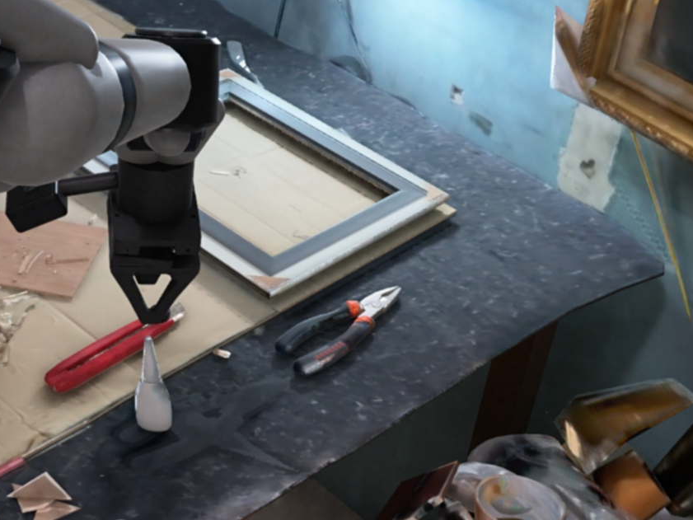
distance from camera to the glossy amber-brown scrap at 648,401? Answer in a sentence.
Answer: Along the camera's viewing axis, the glossy amber-brown scrap at 648,401 is 1200 millimetres out.
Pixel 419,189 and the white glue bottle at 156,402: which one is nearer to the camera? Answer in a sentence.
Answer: Weighing pixel 419,189 against the white glue bottle at 156,402 for camera distance, the nearer is the white glue bottle at 156,402.
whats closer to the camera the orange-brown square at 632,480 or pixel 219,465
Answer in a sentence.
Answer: Between pixel 219,465 and the orange-brown square at 632,480, the nearer to the camera turns out to be pixel 219,465.
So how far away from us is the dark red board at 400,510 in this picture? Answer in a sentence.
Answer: The dark red board at 400,510 sits 1094 millimetres from the camera.
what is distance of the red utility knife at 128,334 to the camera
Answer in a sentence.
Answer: The distance from the camera to the red utility knife at 128,334 comes out to 1140 millimetres.
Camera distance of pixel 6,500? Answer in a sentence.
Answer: Relative to the camera, pixel 6,500 sits at a depth of 976 millimetres.
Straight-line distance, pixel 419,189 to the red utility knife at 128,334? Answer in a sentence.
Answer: Measured point to point, pixel 419,189 and the red utility knife at 128,334 are 416 millimetres apart.
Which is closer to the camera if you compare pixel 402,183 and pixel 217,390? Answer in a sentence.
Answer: Between pixel 402,183 and pixel 217,390, the one more in the foreground is pixel 217,390.
